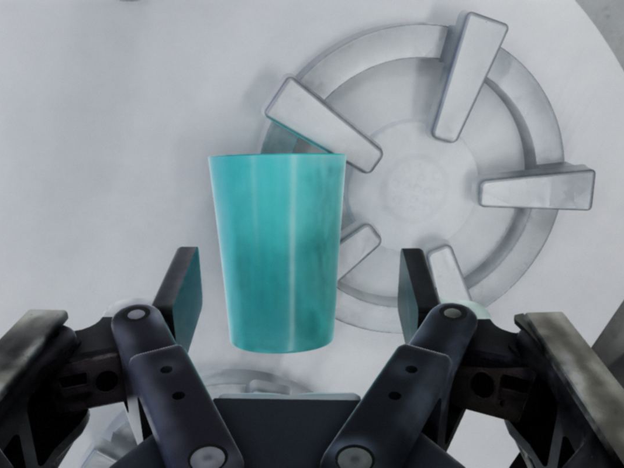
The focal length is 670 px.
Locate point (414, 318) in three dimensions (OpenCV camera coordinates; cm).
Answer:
(2.7, 2.2, 17.5)

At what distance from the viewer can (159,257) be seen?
0.921ft

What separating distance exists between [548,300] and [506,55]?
118mm

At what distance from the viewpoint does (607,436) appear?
12.1 cm

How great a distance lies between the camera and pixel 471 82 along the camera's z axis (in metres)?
0.250

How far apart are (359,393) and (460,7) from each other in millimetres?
176

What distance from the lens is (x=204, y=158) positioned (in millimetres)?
271

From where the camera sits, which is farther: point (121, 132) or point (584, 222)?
point (584, 222)

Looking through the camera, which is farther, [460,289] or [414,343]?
[460,289]

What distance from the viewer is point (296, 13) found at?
0.848 ft

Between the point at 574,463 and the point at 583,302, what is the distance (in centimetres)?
20.9

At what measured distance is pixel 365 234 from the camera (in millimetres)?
263

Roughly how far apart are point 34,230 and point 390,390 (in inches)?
7.60

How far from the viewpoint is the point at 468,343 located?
0.153 metres

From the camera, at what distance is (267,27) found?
25.9cm

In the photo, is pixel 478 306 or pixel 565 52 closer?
pixel 478 306

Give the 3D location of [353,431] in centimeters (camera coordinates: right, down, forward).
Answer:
(0.7, 3.5, 11.9)

